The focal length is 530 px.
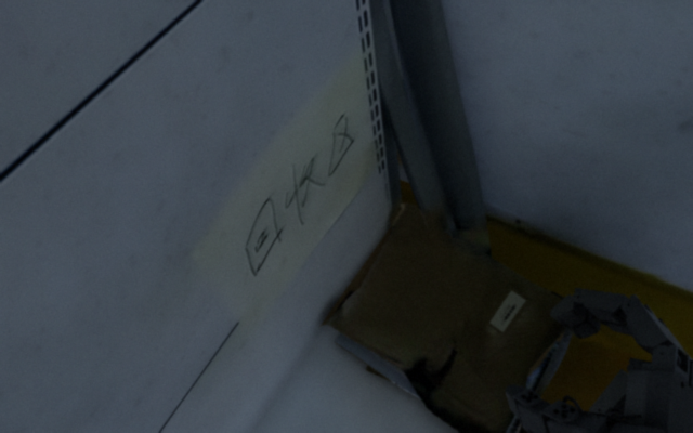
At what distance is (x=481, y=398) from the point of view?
64.8 centimetres

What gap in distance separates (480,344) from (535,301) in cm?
10.0

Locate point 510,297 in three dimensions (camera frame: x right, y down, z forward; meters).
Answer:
(0.225, 0.111, 0.722)

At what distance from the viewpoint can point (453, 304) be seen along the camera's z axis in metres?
0.720

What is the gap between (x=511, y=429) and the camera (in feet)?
2.060

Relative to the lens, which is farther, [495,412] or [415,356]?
[415,356]

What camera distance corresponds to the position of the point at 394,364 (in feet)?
2.217

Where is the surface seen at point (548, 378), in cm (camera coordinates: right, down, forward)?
(25.6, 20.5, 66.8)

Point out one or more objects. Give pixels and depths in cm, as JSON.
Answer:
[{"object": "flattened carton", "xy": [364, 352], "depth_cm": 71.4}]

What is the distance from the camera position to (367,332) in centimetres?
70.6

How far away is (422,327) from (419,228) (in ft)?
0.532

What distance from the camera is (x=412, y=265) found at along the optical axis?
2.518 ft

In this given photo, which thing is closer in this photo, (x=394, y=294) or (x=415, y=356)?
(x=415, y=356)

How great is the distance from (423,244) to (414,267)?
44 millimetres

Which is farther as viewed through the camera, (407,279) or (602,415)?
(407,279)

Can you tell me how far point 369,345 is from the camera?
69.4 centimetres

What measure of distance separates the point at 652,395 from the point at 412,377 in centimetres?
31.0

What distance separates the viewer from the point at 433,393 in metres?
0.657
